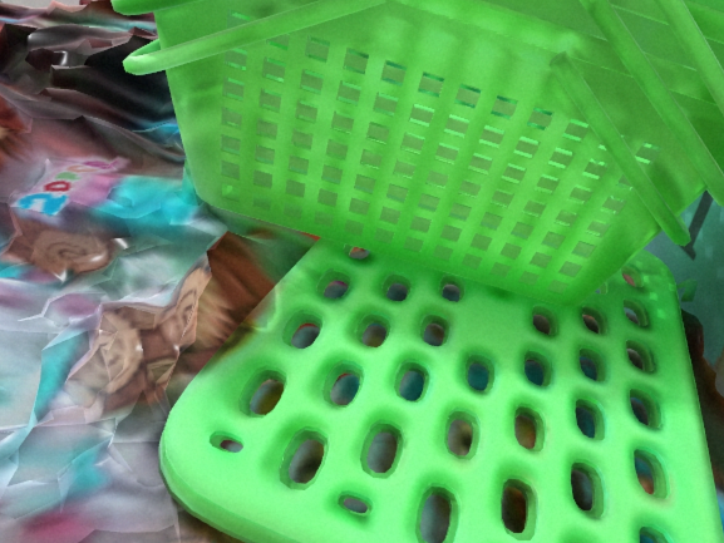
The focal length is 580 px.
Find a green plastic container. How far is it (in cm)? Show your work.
Pixel: (685, 513)
Opposite edges: (160, 441), (709, 461)
Size in pixels = √((709 - 160)² + (461 - 441)²) = 549 px
True size ≈ 15.3 cm
Depth = focal length × true size / size in pixels = 580 × 15.3 / 549 = 16.2 cm
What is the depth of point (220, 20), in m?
0.16
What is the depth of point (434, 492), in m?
0.15
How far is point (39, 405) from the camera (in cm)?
15.9
